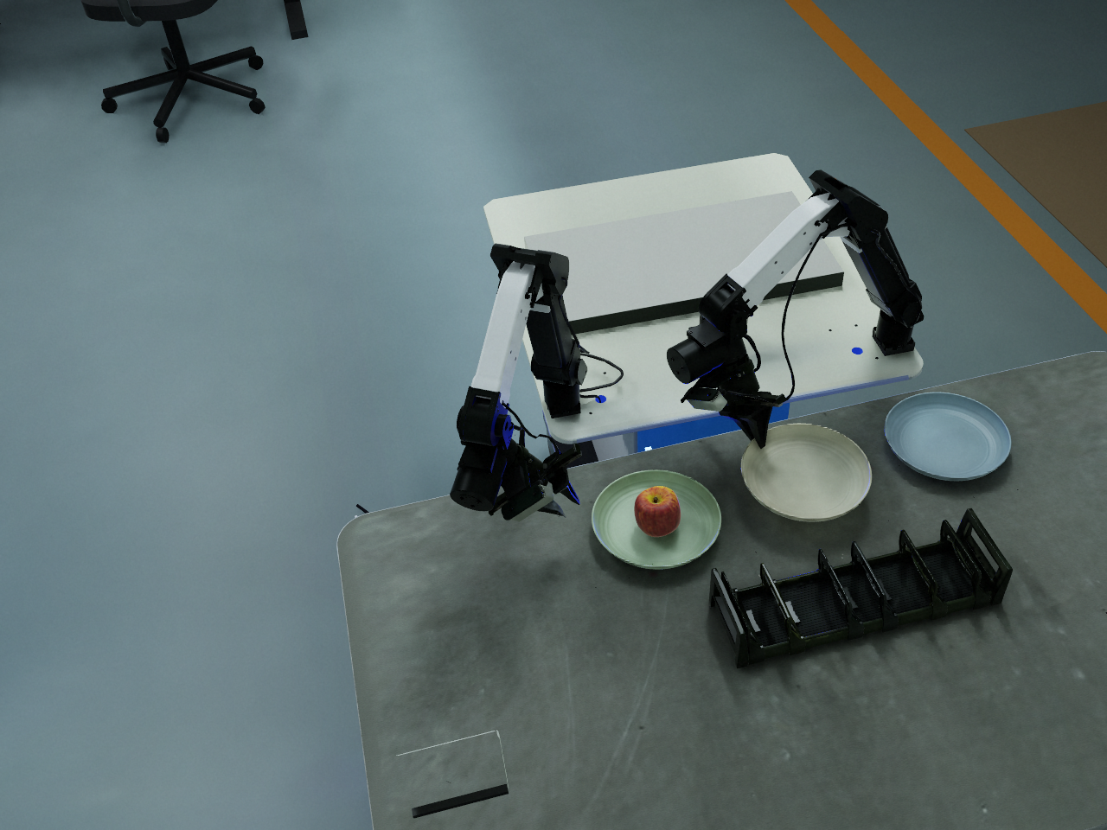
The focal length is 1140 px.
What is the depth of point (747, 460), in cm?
178.7
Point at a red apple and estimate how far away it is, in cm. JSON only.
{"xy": [656, 512], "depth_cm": 169.2}
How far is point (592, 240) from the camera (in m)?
2.229
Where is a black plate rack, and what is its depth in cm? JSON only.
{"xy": [760, 615], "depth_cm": 161.7}
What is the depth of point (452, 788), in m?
1.465
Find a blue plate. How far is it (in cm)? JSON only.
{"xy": [976, 441], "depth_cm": 184.2}
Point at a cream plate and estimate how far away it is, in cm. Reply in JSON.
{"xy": [822, 472], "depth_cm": 177.5}
